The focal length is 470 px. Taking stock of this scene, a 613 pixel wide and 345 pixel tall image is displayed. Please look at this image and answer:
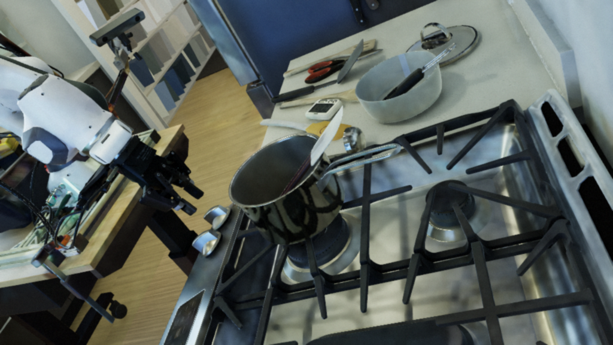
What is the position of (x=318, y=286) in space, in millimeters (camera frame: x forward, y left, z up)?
(652, -16, -158)

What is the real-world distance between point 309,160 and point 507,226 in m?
0.30

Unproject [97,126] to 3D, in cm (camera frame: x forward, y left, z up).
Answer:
(81.4, 36.1, 7.9)

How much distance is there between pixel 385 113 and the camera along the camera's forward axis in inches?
36.52

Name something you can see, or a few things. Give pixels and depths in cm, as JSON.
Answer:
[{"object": "steel saucepan", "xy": [274, 170], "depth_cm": 83.3}, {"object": "range knob", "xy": [218, 219], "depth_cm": 92.8}, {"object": "red handled kitchen scissors", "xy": [329, 69], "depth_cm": 127.7}, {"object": "cast iron stove grate", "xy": [598, 314], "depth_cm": 45.4}]

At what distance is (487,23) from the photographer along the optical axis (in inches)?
42.97

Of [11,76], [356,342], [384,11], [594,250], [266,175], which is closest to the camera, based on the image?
[594,250]

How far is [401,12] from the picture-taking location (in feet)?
4.47

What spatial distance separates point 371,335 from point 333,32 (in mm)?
1042

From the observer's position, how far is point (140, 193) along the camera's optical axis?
1342mm

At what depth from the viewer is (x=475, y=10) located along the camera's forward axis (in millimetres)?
1171

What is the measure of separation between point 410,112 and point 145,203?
0.53 metres

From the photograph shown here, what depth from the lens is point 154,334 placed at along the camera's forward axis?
2.25m

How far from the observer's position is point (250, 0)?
4.583ft

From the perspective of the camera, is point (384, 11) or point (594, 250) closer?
point (594, 250)

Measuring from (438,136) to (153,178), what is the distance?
0.52m

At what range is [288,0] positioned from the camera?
1.38 meters

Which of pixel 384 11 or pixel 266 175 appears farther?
pixel 384 11
